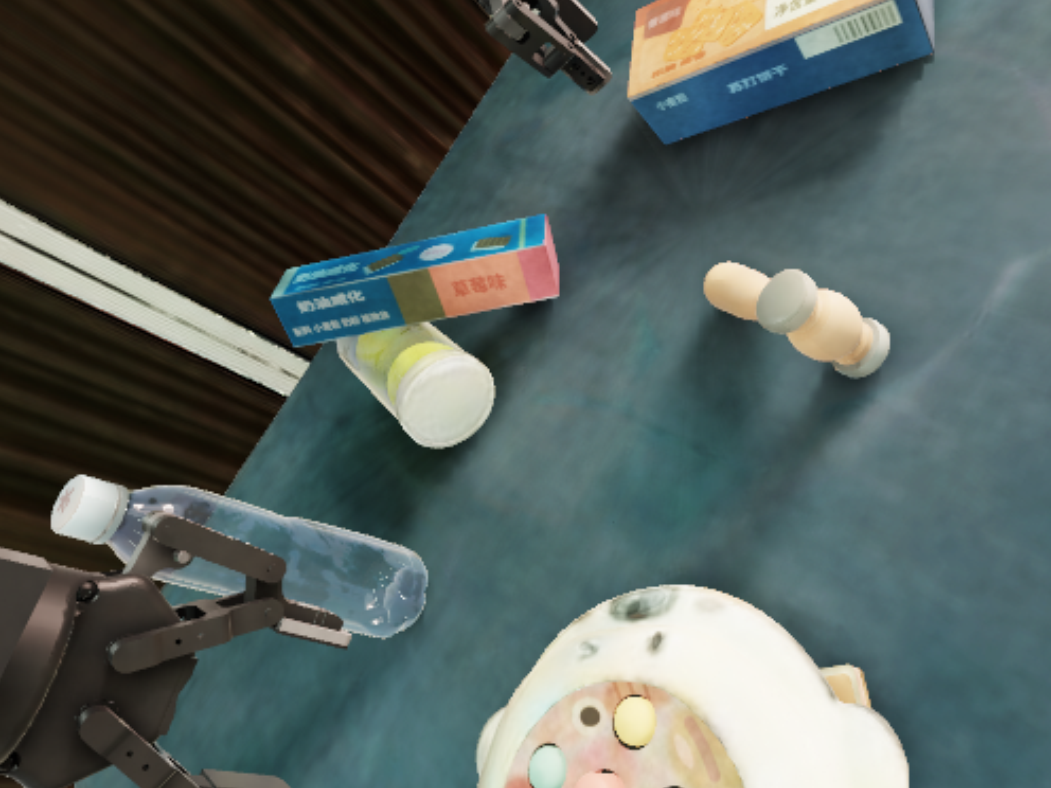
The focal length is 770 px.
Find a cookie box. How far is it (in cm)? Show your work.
Location: (352, 297)
Endpoints: (278, 313), (555, 254)
Apparent size = √((555 − 278)² + (313 − 254)²) = 283 px
Real size ≈ 21.5 cm
Depth = focal length × real size / apparent size = 770 × 21.5 / 283 = 58.5 cm
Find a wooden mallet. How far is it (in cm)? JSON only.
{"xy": [806, 314], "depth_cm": 38.1}
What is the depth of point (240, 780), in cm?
34.7
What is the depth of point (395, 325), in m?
0.591
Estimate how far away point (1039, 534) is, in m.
0.346
